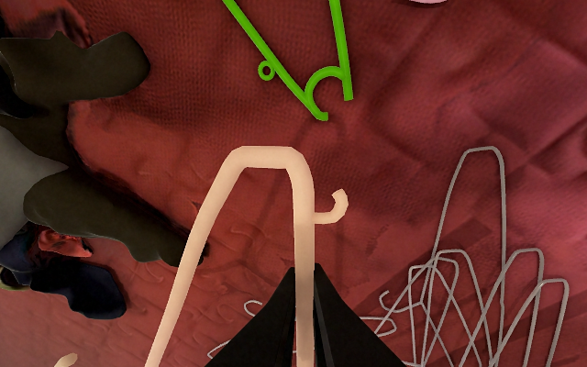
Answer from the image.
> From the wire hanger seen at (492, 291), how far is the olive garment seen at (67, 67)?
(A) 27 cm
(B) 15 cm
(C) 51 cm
(C)
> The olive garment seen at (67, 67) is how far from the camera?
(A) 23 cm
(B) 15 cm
(A)
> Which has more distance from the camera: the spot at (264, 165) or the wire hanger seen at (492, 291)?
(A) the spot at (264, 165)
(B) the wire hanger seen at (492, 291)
(B)
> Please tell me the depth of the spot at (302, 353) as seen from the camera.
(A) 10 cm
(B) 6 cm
(A)
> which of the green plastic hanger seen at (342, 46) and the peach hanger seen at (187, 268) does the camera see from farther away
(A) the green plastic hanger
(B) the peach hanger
(A)
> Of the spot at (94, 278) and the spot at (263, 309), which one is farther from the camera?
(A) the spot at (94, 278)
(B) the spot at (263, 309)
(A)
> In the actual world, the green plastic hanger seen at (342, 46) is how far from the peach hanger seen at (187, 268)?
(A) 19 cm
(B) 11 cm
(A)
